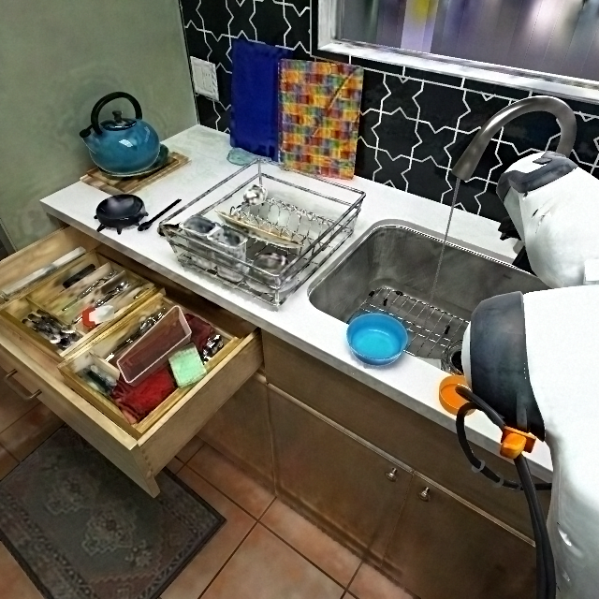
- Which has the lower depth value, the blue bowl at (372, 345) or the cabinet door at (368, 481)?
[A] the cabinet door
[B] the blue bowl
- B
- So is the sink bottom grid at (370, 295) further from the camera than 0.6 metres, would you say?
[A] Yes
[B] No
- A
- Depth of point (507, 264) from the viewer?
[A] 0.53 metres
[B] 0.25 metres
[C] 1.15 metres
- C
